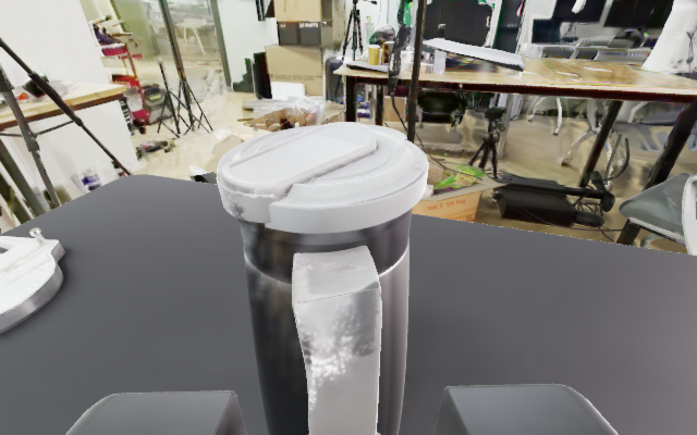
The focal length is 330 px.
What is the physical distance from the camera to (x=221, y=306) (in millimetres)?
373

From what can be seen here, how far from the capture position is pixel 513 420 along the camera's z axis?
0.042m

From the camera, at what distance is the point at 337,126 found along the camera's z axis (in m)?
0.150

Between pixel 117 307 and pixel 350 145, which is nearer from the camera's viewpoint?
pixel 350 145

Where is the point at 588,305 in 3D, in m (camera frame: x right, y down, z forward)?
(0.276, 0.101, 0.375)

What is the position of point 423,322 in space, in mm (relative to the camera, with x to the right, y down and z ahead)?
(81, 114, 354)

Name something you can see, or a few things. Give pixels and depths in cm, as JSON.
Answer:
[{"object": "light grey lid", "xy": [326, 195], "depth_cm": 10.7}]

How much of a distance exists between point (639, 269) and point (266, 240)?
518 mm

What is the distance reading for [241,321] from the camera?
1.165 feet

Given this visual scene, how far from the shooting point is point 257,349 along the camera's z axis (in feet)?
0.552

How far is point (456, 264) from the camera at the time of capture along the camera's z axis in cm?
43.5

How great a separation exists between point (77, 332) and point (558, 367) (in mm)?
485

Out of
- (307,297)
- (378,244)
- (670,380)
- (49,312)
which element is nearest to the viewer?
(307,297)

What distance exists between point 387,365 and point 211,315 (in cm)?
26.5

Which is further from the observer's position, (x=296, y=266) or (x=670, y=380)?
(x=670, y=380)

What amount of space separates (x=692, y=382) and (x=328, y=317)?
395mm

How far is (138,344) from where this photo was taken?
330 mm

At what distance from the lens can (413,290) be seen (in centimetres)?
39.4
